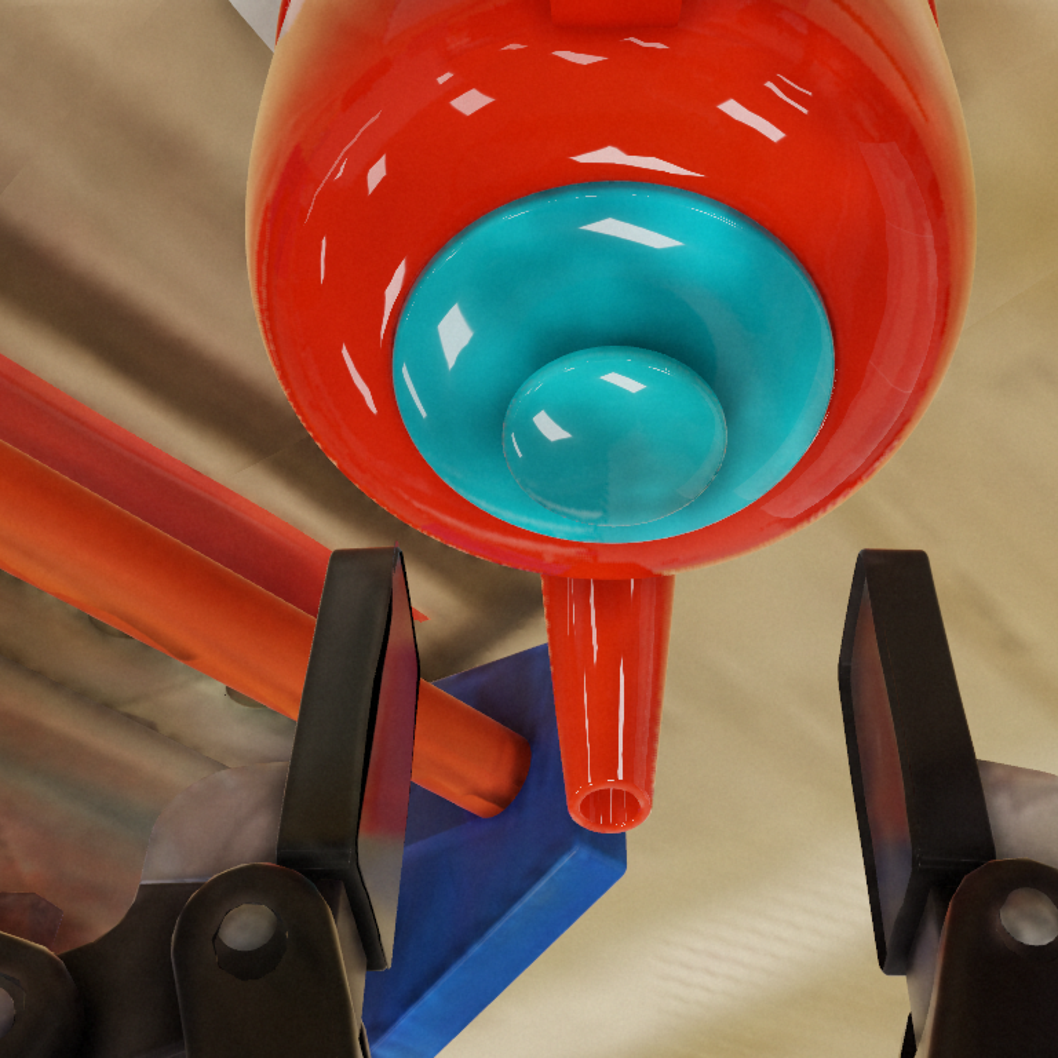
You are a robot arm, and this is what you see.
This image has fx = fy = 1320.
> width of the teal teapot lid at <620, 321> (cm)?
5.5 centimetres.
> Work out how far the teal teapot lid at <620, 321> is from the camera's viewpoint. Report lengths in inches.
6.2 inches.
